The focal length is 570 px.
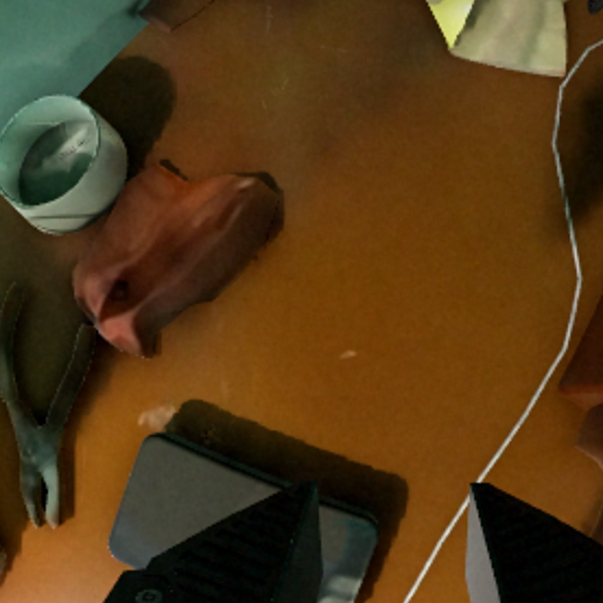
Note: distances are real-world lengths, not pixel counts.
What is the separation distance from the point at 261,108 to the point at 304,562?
0.714 ft

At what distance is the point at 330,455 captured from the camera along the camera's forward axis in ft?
0.798

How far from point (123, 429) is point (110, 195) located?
0.106 metres

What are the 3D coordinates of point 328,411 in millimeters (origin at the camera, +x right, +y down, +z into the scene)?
(11, 48, 246)

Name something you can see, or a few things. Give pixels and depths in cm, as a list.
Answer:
- small white cup [55,156]: 26.6 cm
- reddish-brown cloth [188,226]: 25.7 cm

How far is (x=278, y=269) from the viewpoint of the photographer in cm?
25.6

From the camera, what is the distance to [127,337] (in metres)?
0.243

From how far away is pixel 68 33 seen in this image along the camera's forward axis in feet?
0.817

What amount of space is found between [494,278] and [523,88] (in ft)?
0.347

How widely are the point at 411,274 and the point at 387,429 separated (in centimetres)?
7.1

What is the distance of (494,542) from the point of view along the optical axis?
0.319 feet

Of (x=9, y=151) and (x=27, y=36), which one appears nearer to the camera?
(x=27, y=36)

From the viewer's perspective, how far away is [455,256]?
25.4cm

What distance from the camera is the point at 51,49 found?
24.6cm

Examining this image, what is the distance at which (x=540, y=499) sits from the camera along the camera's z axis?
0.775 ft

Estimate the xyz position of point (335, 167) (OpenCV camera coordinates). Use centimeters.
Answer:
(1.5, -6.3, 26.3)

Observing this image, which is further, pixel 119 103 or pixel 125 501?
pixel 119 103

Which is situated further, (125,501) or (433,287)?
(433,287)
